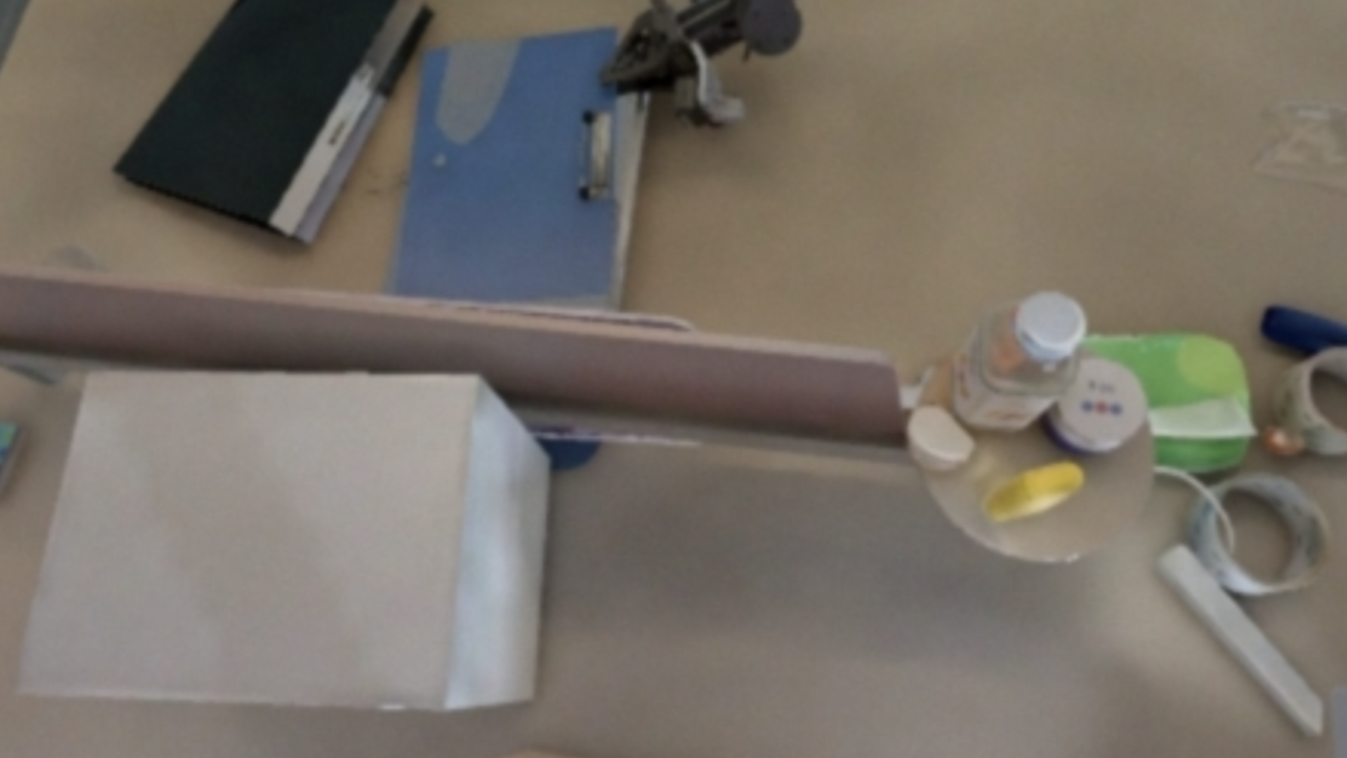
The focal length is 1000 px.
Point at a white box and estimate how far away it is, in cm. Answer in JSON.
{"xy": [342, 523], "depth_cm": 66.6}
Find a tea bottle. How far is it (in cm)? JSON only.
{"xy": [998, 400], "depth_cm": 70.5}
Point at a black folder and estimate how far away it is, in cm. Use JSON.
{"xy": [289, 87], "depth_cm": 109.9}
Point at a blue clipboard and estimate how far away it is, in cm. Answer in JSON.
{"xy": [538, 231], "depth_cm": 100.5}
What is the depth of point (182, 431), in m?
0.70
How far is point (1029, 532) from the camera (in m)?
0.76
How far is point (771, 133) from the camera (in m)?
1.07
